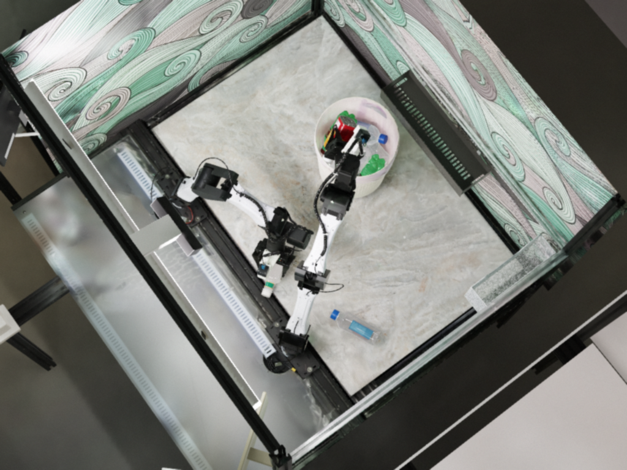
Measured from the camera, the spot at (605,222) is 3.1 meters away.
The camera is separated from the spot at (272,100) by 3.9 meters.
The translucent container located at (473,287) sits 3.4 meters from the camera.
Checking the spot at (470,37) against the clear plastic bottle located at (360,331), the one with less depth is the spot at (470,37).
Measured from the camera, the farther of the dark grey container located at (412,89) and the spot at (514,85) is the dark grey container located at (412,89).
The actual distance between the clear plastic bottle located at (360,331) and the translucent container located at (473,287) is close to 0.5 meters.
